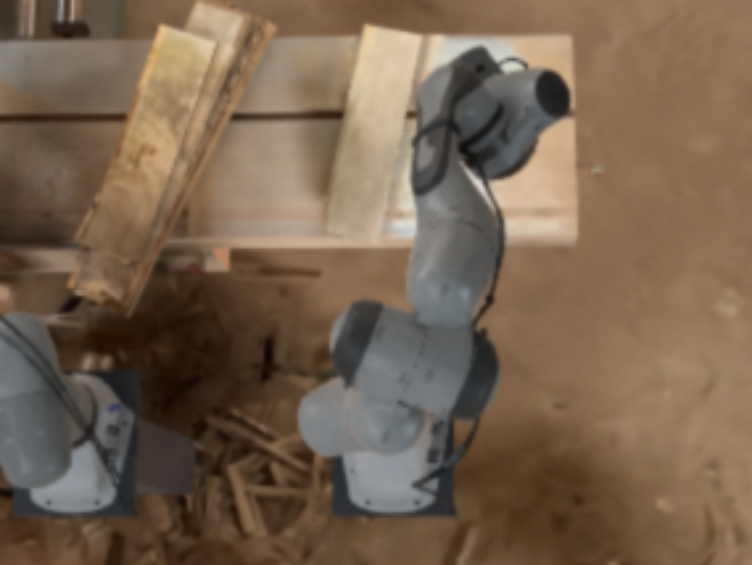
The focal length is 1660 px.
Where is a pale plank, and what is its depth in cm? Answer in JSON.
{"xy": [357, 201], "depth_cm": 279.7}
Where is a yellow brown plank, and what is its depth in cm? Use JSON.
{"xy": [154, 120], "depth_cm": 268.7}
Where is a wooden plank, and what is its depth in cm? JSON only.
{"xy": [225, 30], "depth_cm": 273.7}
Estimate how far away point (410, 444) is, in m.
2.118
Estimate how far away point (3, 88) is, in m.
2.882
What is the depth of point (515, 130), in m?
2.313
